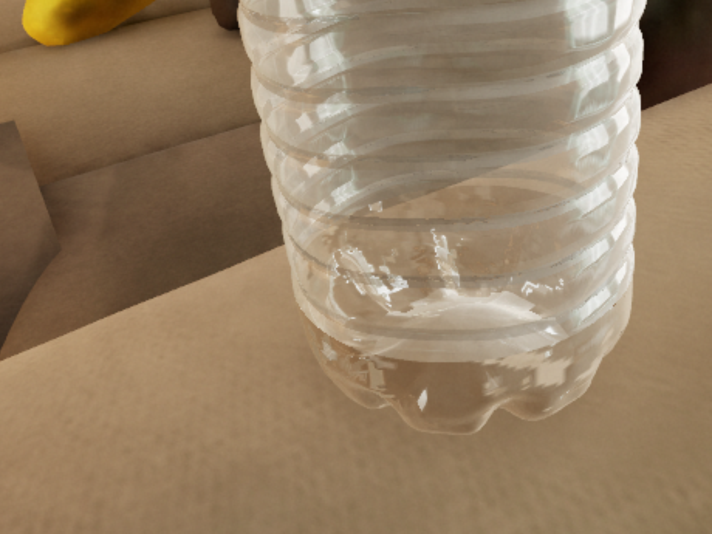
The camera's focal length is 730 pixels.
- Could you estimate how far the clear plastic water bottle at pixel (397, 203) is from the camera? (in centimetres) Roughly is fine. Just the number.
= 10
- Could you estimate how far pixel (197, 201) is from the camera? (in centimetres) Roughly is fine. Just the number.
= 71
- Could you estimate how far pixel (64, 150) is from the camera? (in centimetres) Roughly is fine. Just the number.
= 85
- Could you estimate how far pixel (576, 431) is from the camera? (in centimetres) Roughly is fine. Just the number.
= 13
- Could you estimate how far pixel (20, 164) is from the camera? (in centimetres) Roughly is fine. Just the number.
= 83
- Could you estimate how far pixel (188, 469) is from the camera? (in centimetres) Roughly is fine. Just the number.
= 13
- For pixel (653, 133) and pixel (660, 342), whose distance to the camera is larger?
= pixel (653, 133)
